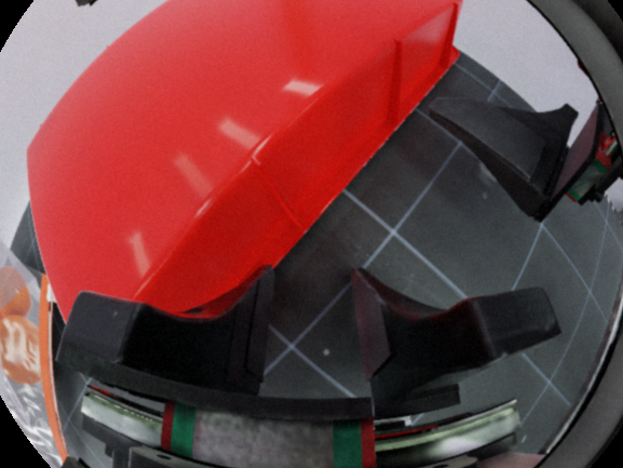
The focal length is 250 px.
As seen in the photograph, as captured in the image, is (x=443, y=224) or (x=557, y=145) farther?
(x=443, y=224)

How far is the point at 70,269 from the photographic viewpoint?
0.095m

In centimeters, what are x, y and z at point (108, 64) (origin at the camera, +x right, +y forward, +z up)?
(-18.6, 13.5, 14.9)

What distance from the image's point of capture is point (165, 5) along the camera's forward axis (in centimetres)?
15.0

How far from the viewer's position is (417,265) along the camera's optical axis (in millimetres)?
162

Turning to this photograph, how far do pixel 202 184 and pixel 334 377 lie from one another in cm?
14.3

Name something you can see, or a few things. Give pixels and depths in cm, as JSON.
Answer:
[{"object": "clear bag", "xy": [45, 288], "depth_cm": 13.5}]

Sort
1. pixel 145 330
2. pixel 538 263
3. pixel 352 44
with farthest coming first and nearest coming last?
pixel 538 263 → pixel 352 44 → pixel 145 330

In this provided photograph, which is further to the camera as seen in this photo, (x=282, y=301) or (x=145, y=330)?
(x=282, y=301)

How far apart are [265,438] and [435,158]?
0.675 ft

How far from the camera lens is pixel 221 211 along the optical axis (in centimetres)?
10.3

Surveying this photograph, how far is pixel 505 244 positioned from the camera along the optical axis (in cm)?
15.9

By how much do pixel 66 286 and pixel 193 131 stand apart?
0.117 meters

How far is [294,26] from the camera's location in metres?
0.118

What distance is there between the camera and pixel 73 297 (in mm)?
91

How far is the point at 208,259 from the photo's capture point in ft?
0.387

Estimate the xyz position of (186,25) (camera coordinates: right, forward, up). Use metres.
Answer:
(-0.103, 0.133, 0.164)

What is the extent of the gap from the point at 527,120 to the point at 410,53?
9.3cm
